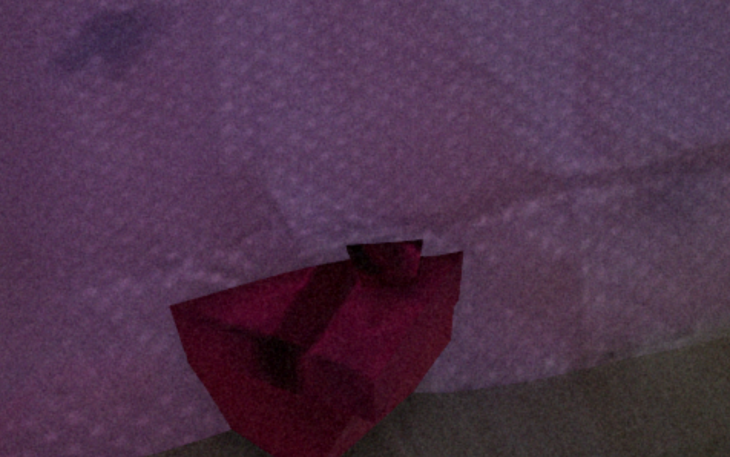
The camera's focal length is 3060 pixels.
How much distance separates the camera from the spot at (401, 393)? 1.61 m
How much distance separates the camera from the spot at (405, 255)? 1.57 m
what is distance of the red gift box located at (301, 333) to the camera 1.55 m
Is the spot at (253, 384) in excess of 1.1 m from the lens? yes
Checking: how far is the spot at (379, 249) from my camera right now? 1.57 m
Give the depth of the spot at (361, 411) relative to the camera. 1.54 m
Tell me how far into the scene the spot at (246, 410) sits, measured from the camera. 1.58 m
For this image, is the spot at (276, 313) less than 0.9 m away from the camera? no
